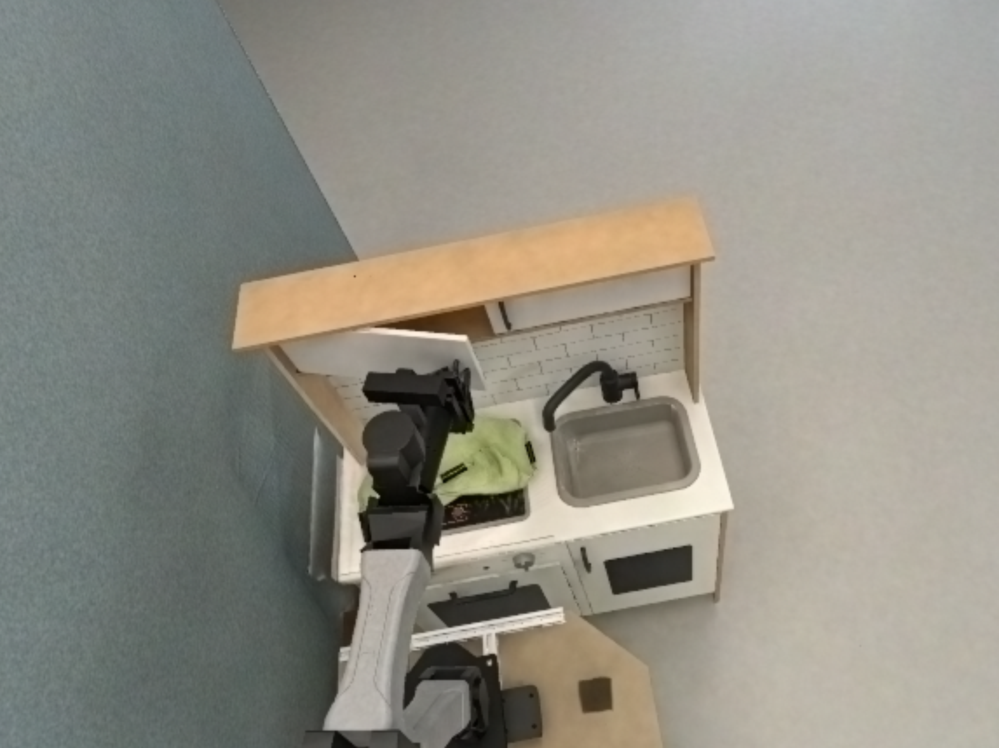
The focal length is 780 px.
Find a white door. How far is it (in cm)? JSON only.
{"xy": [663, 571], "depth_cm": 145.7}
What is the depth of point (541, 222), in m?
2.398
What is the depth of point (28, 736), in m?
0.701
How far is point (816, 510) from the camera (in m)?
1.785
